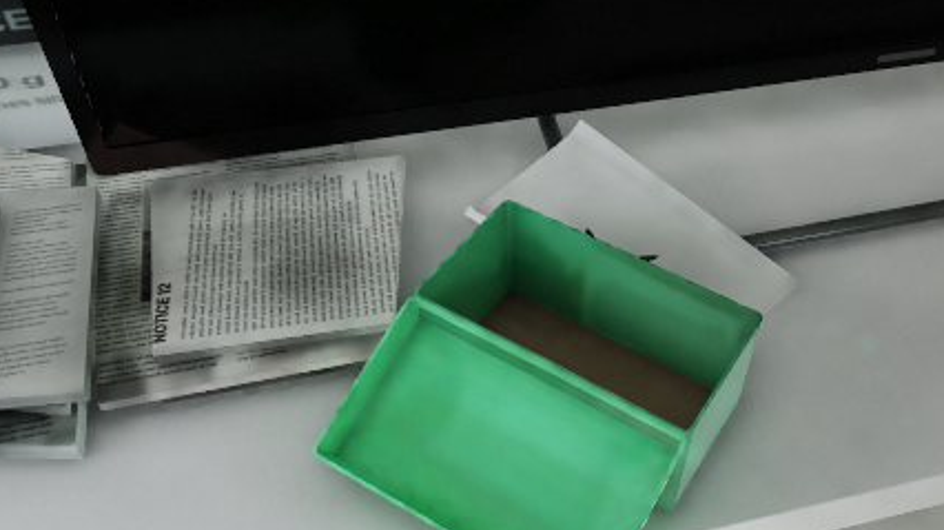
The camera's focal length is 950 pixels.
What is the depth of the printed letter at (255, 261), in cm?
47.5
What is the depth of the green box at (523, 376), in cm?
42.0
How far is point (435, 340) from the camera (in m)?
0.428
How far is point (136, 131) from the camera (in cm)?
48.6
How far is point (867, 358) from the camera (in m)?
0.491
